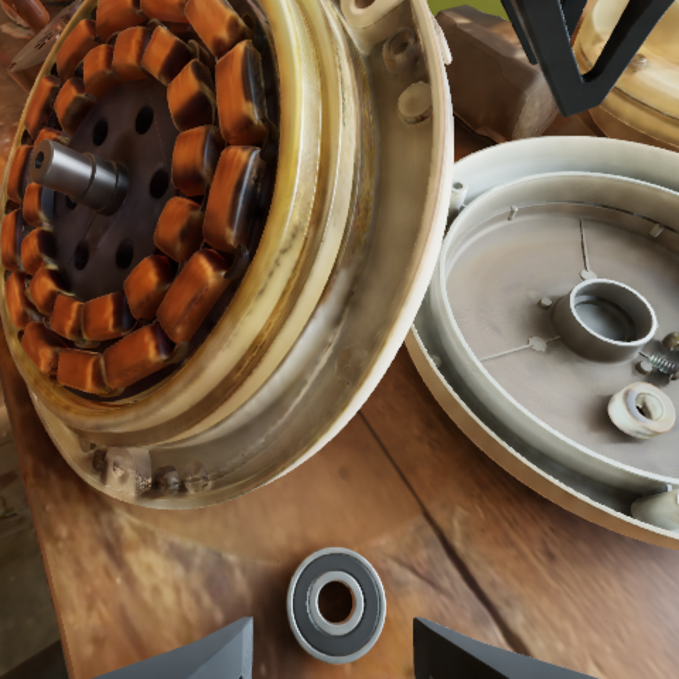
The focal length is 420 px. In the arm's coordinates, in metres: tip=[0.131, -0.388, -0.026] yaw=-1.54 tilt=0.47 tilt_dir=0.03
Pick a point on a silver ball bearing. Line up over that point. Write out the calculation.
Silver ball bearing: pixel (364, 631)
Where the gripper would land: (330, 637)
Offset right in the picture ≈ 0.011 m
Offset up in the picture ≈ 0.001 m
Picture right, in the arm's axes = (cos(yaw), sin(yaw)) = (cos(-1.54), sin(-1.54)) = (0.031, -1.000)
Picture up, in the arm's axes = (-sin(yaw), cos(yaw)) = (1.000, 0.031)
Move = offset right · picture right + offset up · picture up = 0.011 · (0.031, -1.000) + 0.001 · (1.000, 0.031) = (0.001, -0.011) m
New position = tip + move = (0.131, -0.388) + (0.001, -0.011) = (0.132, -0.399) m
Length of the move = √(0.001² + (-0.011)²) = 0.011 m
Already lined up (within 0.02 m)? 0.011 < 0.02, so yes
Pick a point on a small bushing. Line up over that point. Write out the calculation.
Small bushing: pixel (658, 409)
Where the gripper would land: (330, 637)
Offset right in the picture ≈ 0.131 m
Offset up in the picture ≈ 0.073 m
Picture right, in the arm's axes = (cos(yaw), sin(yaw)) = (cos(-1.54), sin(-1.54)) = (0.031, -1.000)
Picture up, in the arm's axes = (-sin(yaw), cos(yaw)) = (1.000, 0.031)
Move = offset right · picture right + offset up · picture up = 0.131 · (0.031, -1.000) + 0.073 · (1.000, 0.031) = (0.077, -0.129) m
New position = tip + move = (0.131, -0.388) + (0.077, -0.129) = (0.208, -0.517) m
Length of the move = √(0.077² + (-0.129)²) = 0.150 m
Already lined up (within 0.02 m)? 0.150 ≥ 0.02, so no
